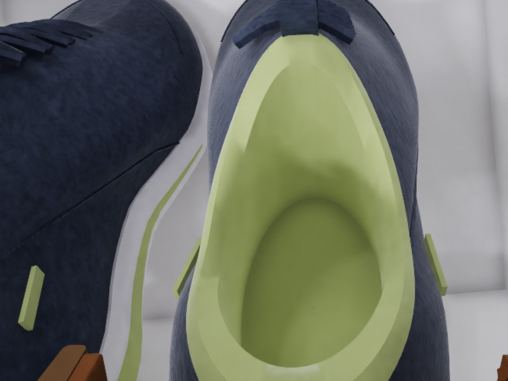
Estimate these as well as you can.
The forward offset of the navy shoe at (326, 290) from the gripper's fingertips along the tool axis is 7 cm.
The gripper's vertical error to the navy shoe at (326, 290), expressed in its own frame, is 3 cm down.
